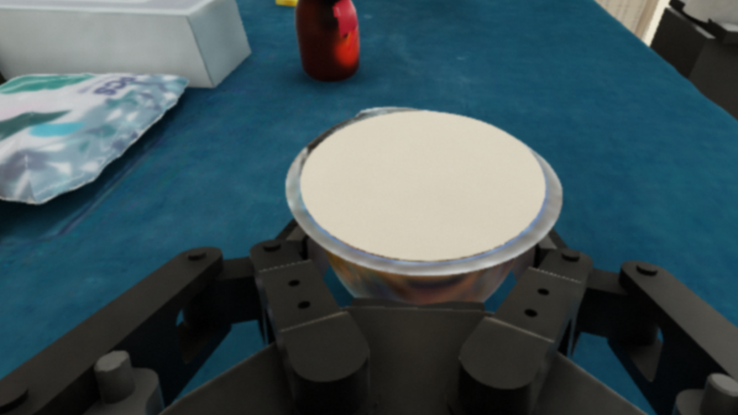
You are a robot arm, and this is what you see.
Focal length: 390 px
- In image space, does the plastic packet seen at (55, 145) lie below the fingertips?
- No
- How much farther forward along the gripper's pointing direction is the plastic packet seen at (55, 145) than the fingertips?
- 2.5 inches
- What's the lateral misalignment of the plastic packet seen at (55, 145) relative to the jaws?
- Left 8.2 inches
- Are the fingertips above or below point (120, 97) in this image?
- Below
